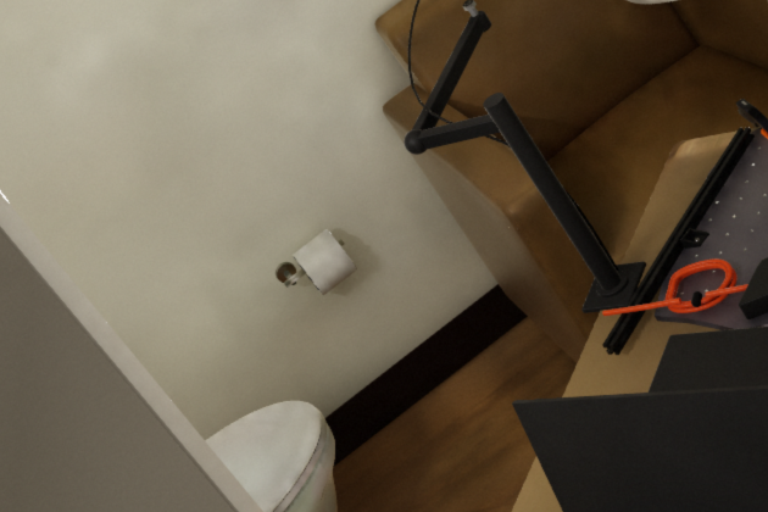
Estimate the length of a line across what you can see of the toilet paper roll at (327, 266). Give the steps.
Actual span ≈ 11.7 cm
Edges: (309, 242), (340, 282)
Apparent span = √((340 − 309)² + (282 − 242)²) = 51 px
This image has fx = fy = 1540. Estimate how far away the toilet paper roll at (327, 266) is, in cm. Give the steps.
Depth = focal length × actual span / apparent span = 1540 × 11.7 / 51 = 353.3 cm
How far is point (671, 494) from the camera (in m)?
1.832
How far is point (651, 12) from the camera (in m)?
3.438
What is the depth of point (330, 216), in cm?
361.0
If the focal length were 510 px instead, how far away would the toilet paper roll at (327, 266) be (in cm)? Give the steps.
Depth = focal length × actual span / apparent span = 510 × 11.7 / 51 = 117.0 cm
